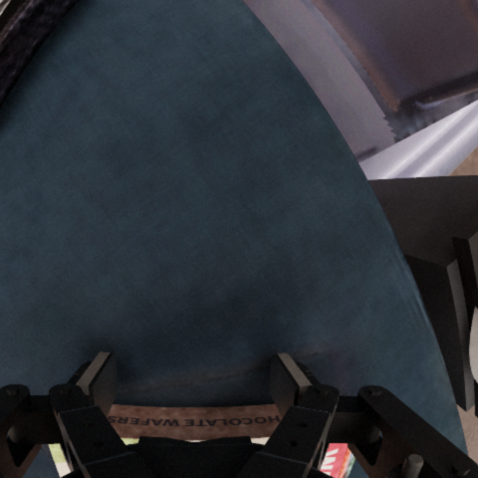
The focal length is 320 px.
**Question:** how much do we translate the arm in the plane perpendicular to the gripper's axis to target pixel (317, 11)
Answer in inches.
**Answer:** right 5.0 inches, up 11.7 inches

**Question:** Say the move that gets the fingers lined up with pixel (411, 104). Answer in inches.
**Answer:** right 8.5 inches, up 7.6 inches

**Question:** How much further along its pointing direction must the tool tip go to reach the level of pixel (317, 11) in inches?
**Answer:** 4.9 inches

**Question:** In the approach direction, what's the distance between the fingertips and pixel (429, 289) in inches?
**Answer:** 1.1 inches

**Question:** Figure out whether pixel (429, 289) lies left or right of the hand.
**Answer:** right

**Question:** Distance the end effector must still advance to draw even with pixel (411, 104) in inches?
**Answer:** 4.3 inches

